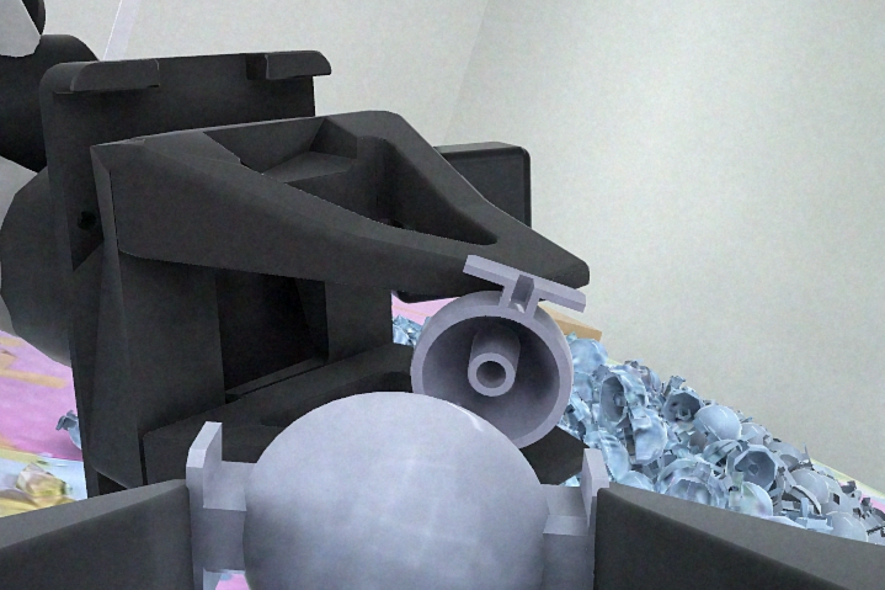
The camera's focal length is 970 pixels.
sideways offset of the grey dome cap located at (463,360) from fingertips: right: 0.010 meters
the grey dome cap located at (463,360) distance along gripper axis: 0.073 meters
